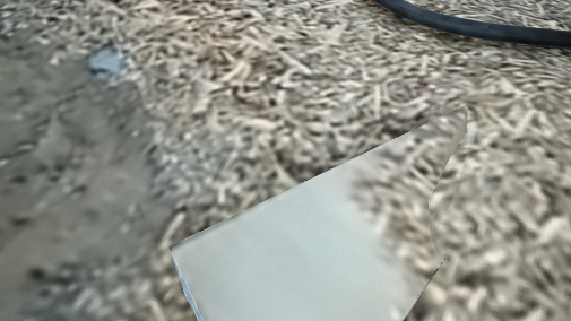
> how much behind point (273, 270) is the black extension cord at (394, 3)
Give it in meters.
0.083
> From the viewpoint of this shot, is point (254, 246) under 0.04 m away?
No.
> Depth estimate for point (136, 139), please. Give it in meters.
0.170
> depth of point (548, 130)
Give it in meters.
0.120
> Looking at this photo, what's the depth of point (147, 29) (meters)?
0.195
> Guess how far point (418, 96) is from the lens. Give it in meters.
0.150
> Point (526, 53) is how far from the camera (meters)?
0.160
